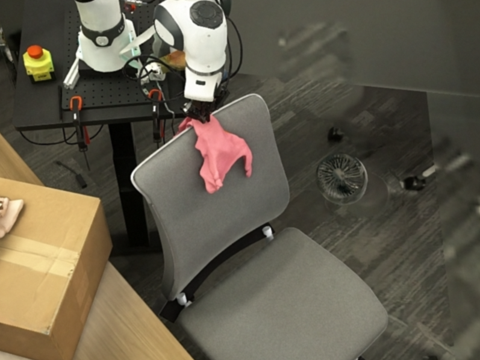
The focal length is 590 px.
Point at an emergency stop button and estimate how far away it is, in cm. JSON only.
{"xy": [38, 69], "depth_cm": 170.4}
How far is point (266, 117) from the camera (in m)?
1.567
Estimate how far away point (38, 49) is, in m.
1.701
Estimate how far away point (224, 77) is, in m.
1.693
